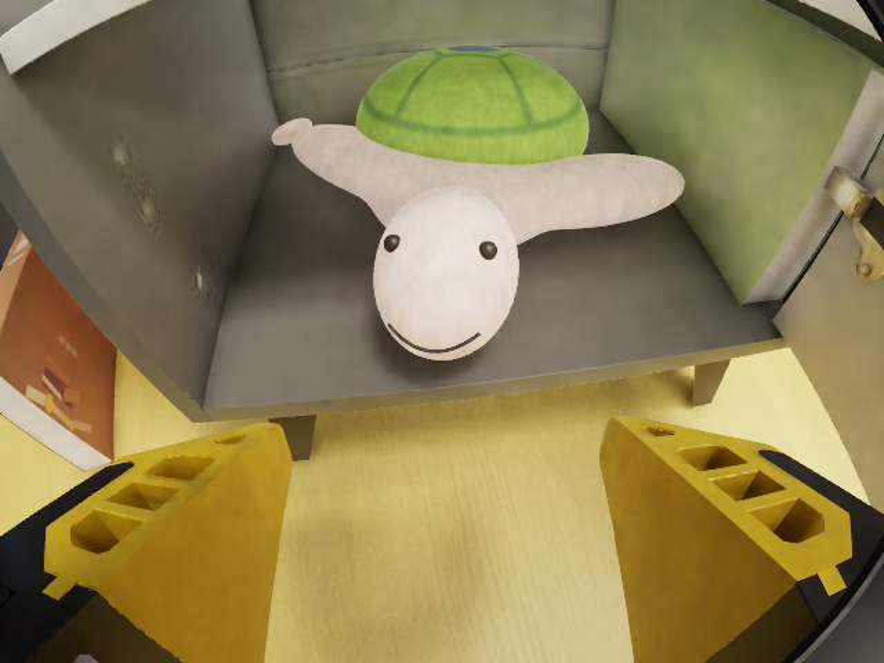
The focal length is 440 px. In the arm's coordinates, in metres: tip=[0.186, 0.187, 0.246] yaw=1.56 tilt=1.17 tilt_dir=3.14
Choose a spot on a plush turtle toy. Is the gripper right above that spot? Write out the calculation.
Plush turtle toy: pixel (499, 154)
Going straight down, the gripper lands at: (456, 560)
Gap right in the image ~ 0.032 m
Gap up in the image ~ 0.178 m
Image right, in the arm's axes = (cos(yaw), sin(yaw)) = (cos(1.56), sin(1.56)) = (0.011, 1.000)
Image up, in the arm's axes = (-sin(yaw), cos(yaw)) = (-1.000, 0.011)
Move = gap right * image right + gap up * image up = 0.032 * (0.011, 1.000) + 0.178 * (-1.000, 0.011) = (-0.178, 0.034) m
Goal = tip + move = (0.186, 0.187) + (-0.178, 0.034) = (0.008, 0.221) m
Distance to move = sqrt((-0.178)**2 + 0.034**2) = 0.181 m
Lined up (within 0.02 m)? 0.181 >= 0.02, so no
